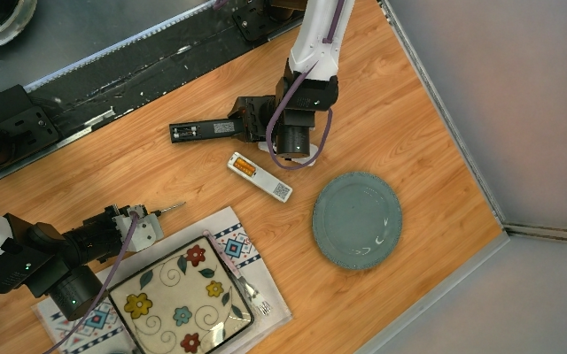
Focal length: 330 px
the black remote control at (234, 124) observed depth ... 71 centimeters
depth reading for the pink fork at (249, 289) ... 71 centimeters
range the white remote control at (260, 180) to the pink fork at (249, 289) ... 23 centimeters
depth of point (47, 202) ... 63 centimeters
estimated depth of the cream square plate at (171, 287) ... 67 centimeters
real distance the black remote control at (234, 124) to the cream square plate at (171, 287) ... 36 centimeters
